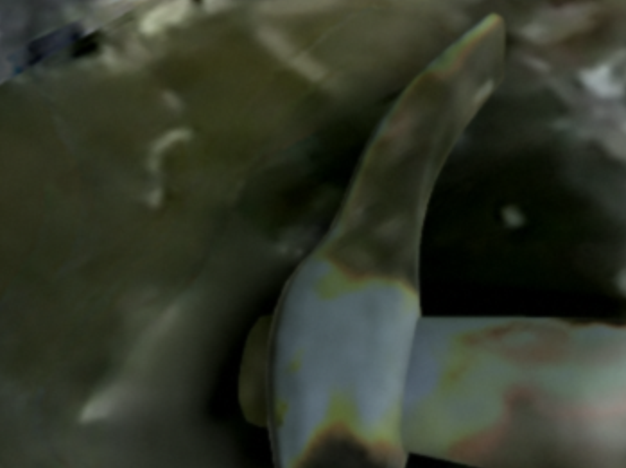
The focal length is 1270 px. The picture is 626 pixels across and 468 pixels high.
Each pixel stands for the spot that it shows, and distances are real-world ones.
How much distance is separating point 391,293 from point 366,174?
0.095 feet

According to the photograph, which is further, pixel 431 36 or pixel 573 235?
pixel 431 36

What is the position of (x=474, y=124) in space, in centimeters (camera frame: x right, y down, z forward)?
(3.1, -2.1, 24.7)

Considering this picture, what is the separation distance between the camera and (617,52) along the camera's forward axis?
25.9 cm

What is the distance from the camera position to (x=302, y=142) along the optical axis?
0.244 meters

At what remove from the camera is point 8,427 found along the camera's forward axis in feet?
0.670

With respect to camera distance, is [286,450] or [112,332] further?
[112,332]

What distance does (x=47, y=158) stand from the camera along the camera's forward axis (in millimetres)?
242

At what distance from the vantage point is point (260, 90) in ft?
0.832

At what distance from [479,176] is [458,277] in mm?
24

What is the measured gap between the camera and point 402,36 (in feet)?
0.862

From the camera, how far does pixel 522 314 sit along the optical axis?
218mm

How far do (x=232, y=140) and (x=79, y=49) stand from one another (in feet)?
0.136

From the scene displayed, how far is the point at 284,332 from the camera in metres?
0.188

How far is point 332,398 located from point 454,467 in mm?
30

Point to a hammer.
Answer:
(339, 424)

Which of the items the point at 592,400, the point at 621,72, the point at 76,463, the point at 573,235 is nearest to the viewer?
the point at 592,400

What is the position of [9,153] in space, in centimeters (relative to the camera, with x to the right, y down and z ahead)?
(-5.7, -1.5, 24.3)
